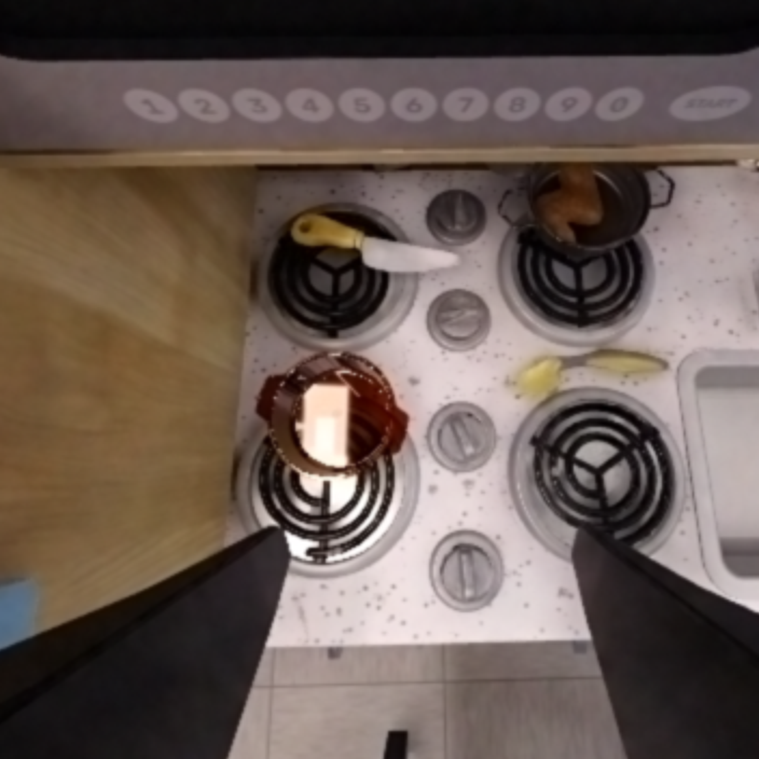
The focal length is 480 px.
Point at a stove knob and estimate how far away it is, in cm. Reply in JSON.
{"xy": [460, 432], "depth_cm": 35.8}
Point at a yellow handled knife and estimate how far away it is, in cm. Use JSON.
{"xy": [324, 227], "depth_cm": 38.9}
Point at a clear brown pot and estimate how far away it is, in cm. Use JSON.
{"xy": [307, 406], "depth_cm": 36.2}
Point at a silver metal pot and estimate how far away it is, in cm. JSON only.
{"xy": [622, 190], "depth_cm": 41.3}
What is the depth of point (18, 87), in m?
0.140
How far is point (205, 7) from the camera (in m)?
0.124
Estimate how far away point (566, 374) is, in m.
0.392
